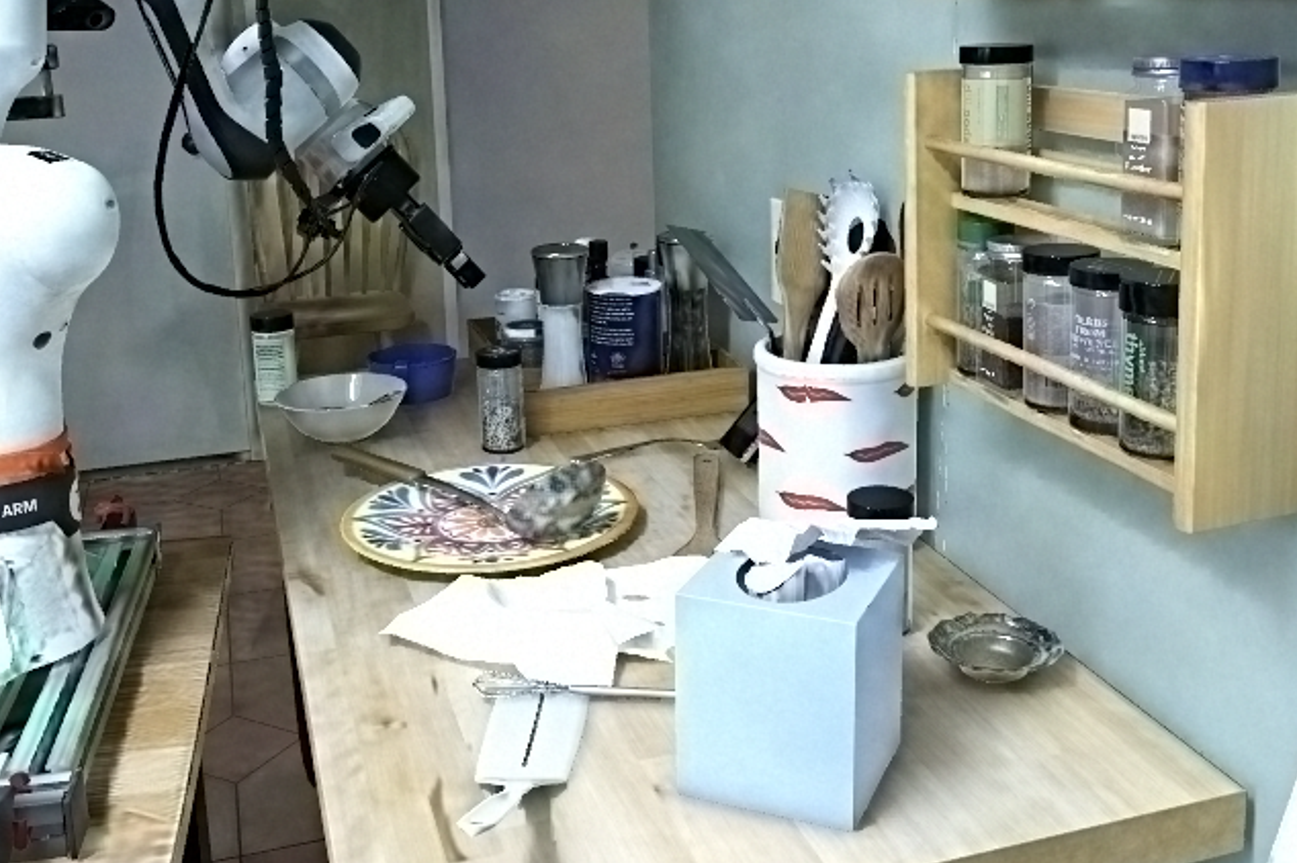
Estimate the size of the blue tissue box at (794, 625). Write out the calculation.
Real span ≈ 17.3 cm
Endpoints: (760, 811), (814, 523)
Apparent span = √((814 - 760)² + (811 - 523)²) = 293 px
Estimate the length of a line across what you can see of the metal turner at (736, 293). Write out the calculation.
Real span ≈ 13.5 cm
Endpoints: (680, 227), (775, 338)
Apparent span = √((775 - 680)² + (338 - 227)²) = 146 px
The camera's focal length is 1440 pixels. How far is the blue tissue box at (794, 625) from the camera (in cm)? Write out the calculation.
Distance = focal length × real span / apparent span = 1440 × 17.3 / 293 = 85.0 cm
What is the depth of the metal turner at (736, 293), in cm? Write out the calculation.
Distance = focal length × real span / apparent span = 1440 × 13.5 / 146 = 133.2 cm
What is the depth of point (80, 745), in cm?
98.3
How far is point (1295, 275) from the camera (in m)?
0.760
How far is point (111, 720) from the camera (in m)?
1.095
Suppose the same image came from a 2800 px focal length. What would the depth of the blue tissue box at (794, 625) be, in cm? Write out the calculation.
Distance = focal length × real span / apparent span = 2800 × 17.3 / 293 = 165.3 cm
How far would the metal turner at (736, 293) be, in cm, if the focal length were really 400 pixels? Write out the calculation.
Distance = focal length × real span / apparent span = 400 × 13.5 / 146 = 37.0 cm
